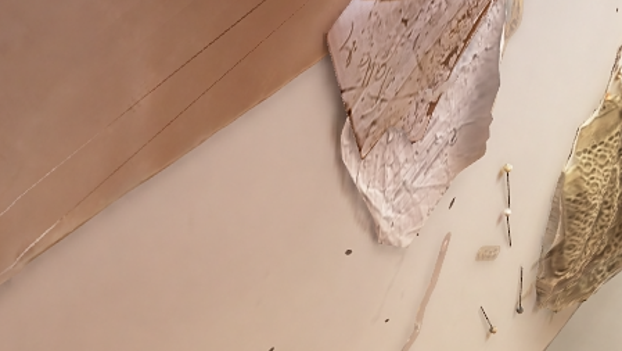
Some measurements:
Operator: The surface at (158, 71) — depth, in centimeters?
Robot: Roughly 41.5 cm
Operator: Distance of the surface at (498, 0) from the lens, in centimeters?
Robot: Roughly 64.3 cm
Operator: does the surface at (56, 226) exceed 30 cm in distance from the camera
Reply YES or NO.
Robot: YES
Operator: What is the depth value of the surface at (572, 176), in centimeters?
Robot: Roughly 87.4 cm
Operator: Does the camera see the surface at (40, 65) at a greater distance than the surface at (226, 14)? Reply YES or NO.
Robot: NO
